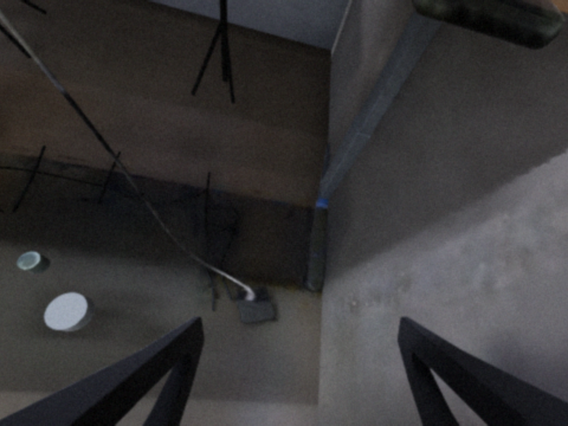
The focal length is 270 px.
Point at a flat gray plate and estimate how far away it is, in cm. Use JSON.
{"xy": [256, 312], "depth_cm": 79.6}
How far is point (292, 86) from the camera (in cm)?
135.7
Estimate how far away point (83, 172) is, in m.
0.910
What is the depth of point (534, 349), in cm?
25.2
